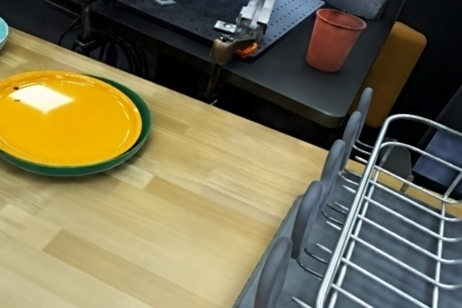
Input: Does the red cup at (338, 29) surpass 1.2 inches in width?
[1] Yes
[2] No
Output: 1
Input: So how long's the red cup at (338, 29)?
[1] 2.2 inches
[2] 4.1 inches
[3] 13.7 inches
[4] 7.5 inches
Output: 2
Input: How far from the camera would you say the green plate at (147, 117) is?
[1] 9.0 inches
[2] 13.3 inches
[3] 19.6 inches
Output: 3
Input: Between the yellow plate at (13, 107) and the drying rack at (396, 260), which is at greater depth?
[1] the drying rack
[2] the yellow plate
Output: 2
